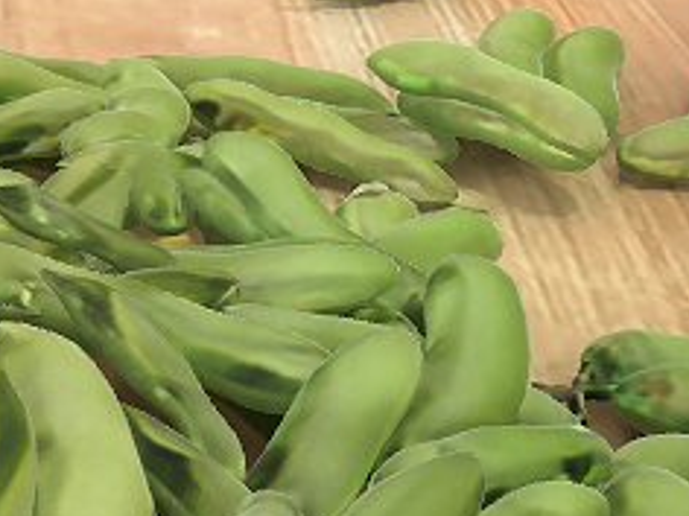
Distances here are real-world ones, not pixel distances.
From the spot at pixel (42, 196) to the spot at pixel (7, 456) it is 58 mm.
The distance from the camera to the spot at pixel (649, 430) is 268 mm.
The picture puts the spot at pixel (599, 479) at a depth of 241 mm.
